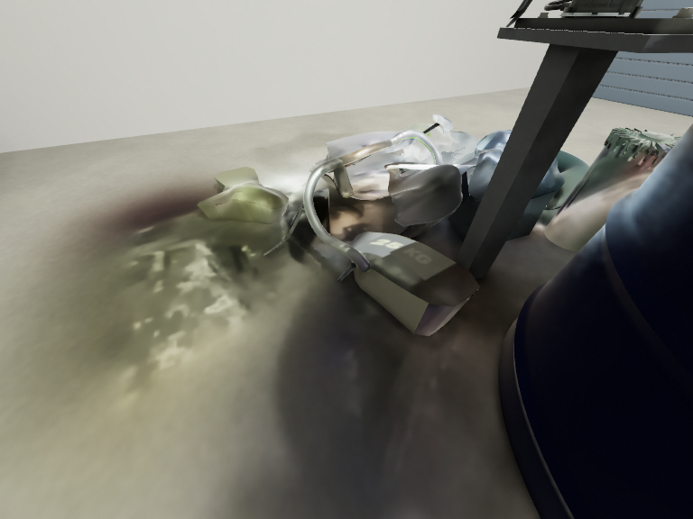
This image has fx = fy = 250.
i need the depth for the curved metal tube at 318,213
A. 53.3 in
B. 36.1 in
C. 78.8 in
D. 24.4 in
D. 24.4 in
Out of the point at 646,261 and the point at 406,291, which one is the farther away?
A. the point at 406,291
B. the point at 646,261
A. the point at 406,291
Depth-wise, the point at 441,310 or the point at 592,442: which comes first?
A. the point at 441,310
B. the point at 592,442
B. the point at 592,442
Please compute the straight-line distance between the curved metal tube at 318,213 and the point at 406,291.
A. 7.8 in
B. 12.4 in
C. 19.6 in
B. 12.4 in
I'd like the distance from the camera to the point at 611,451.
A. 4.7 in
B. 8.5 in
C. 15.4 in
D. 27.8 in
B. 8.5 in
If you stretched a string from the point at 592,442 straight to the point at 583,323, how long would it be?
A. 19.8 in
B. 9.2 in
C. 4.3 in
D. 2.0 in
C. 4.3 in
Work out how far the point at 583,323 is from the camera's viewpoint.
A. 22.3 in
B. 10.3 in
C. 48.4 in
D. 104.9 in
B. 10.3 in
